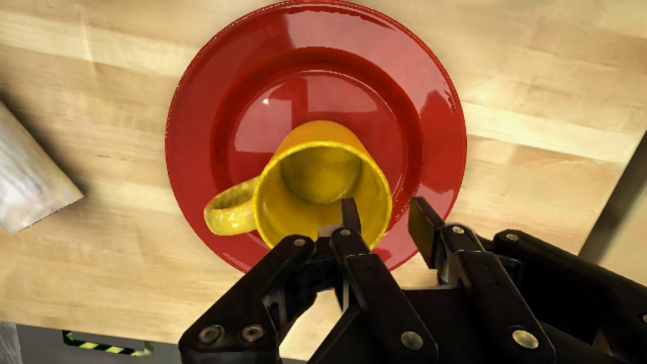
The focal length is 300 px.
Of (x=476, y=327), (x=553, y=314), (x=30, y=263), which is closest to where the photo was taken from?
(x=476, y=327)

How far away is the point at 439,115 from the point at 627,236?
25.8 cm

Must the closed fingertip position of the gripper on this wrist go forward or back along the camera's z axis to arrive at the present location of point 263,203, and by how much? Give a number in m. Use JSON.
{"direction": "forward", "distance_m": 0.030}

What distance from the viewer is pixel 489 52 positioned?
10.07 inches

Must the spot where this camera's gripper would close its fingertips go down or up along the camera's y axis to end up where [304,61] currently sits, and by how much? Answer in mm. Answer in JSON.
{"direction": "up", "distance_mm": 116}

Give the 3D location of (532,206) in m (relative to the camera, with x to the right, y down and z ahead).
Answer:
(0.212, 0.025, 0.306)

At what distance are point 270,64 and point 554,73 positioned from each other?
24.5cm

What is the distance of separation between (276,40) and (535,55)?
0.218 meters

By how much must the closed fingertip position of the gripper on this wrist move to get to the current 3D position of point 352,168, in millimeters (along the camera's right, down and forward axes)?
(-5, -30, 107)

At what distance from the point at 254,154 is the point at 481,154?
215 mm

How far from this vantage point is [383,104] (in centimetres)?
26.6

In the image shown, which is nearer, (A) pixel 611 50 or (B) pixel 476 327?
(B) pixel 476 327

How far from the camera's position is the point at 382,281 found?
0.086 metres

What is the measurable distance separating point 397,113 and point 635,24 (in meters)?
0.206

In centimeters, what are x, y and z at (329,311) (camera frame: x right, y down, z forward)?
(0.6, 15.0, 34.8)

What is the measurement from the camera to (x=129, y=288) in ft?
1.094

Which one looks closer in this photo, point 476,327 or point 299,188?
point 476,327

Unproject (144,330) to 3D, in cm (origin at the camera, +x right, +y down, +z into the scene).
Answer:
(-21.1, 17.4, 35.4)

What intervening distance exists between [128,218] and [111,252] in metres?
0.047

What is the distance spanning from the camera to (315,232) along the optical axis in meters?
0.237

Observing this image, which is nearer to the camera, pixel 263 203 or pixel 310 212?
pixel 263 203

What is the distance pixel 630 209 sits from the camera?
31.0 centimetres

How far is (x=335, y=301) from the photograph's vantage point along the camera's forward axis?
343 millimetres

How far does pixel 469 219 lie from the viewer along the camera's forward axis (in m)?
0.310

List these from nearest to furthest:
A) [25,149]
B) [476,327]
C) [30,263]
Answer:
[476,327] → [25,149] → [30,263]

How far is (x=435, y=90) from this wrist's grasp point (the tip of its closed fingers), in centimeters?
13.3

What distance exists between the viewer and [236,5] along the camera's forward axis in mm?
242
